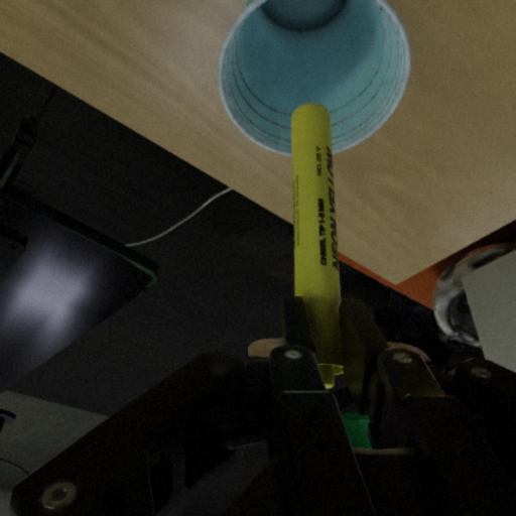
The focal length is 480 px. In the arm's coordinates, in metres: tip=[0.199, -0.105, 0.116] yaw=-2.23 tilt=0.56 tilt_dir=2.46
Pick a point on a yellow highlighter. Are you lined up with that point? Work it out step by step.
Yellow highlighter: at (311, 209)
Going straight down, the gripper lands at: (311, 214)
Offset right in the picture ≈ -0.002 m
Offset up in the picture ≈ 0.015 m
Picture right, in the arm's axes = (cos(yaw), sin(yaw)) = (cos(-2.23), sin(-2.23)) = (-0.612, -0.790)
Picture up, in the arm's axes = (-sin(yaw), cos(yaw)) = (0.790, -0.612)
Move = offset right × picture right + offset up × picture up = -0.002 × (-0.612, -0.790) + 0.015 × (0.790, -0.612) = (0.013, -0.008) m
Goal = tip + move = (0.199, -0.105) + (0.013, -0.008) = (0.212, -0.113) m
Distance to move = √(0.013² + (-0.008)²) = 0.015 m
Lined up (within 0.02 m)? 0.015 < 0.02, so yes
